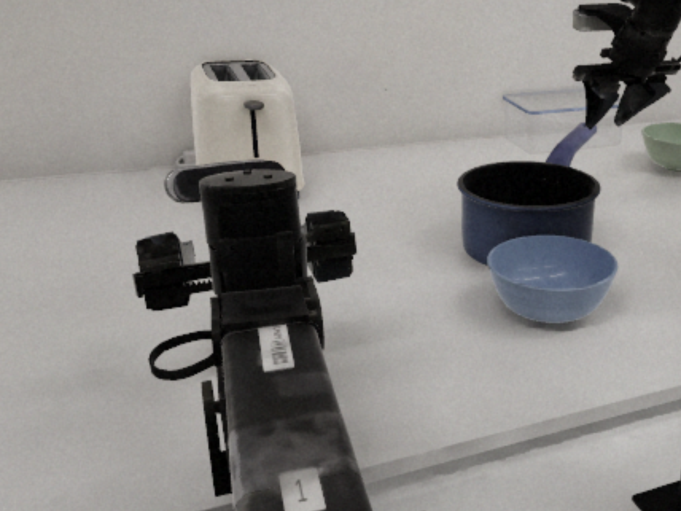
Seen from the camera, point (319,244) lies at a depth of 68 centimeters.
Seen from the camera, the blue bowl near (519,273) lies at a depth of 84 centimeters.
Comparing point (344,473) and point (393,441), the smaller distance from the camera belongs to point (344,473).
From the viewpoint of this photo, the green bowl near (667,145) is 114 centimeters away.
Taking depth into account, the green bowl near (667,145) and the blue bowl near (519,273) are 48 centimeters apart.
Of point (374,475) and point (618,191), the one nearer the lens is point (374,475).
